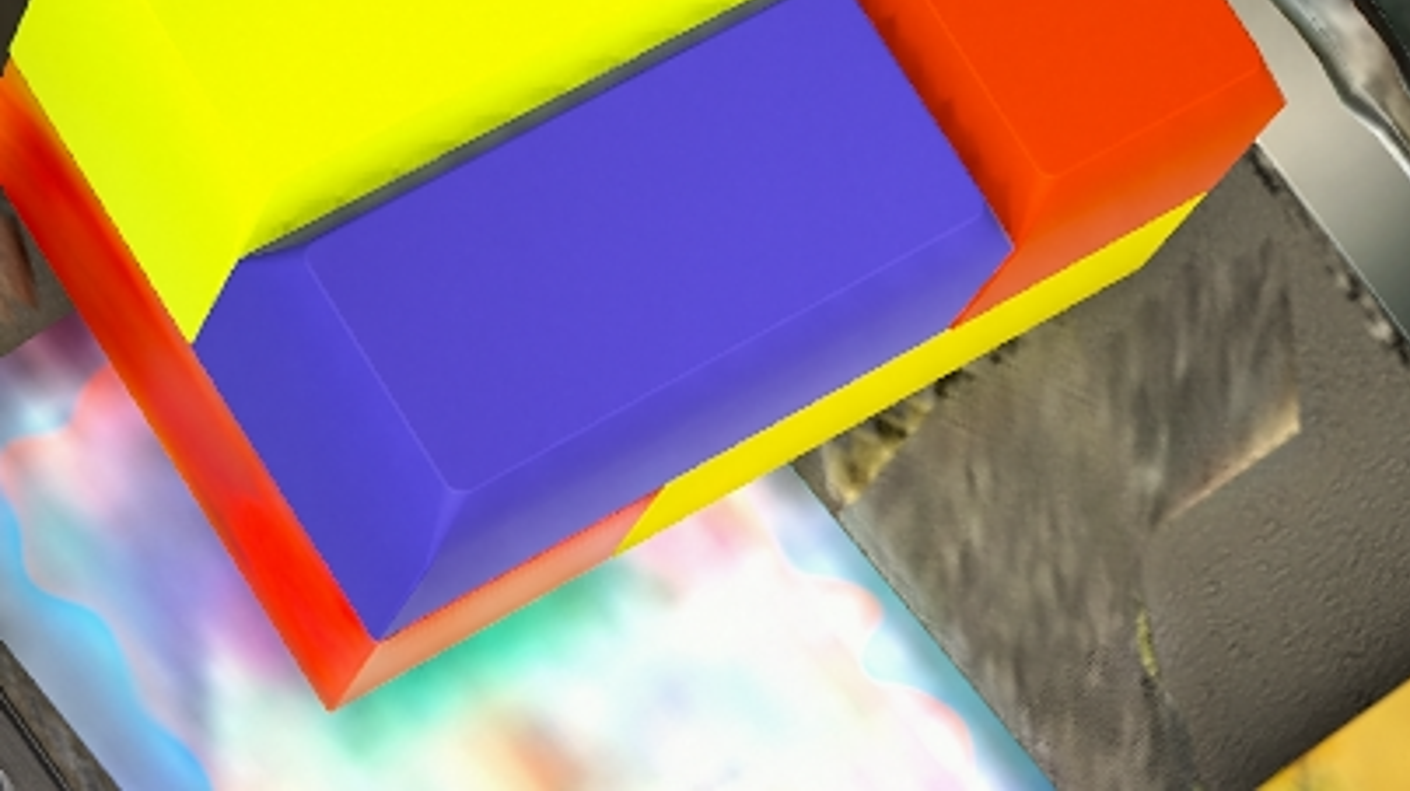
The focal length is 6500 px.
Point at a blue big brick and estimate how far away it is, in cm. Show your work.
Location: (533, 397)
Edges: (269, 472), (926, 112)
Apparent span = √((926 - 269)² + (472 - 112)²) = 749 px
True span ≈ 20.1 cm
Depth = focal length · true span / apparent span = 6500 · 20.1 / 749 = 174.4 cm
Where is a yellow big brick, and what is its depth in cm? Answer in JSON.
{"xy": [190, 54], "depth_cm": 170.1}
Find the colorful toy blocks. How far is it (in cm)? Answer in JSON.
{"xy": [292, 554], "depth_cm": 176.8}
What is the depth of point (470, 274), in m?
1.703
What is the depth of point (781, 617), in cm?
185.5
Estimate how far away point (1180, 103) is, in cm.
179.0
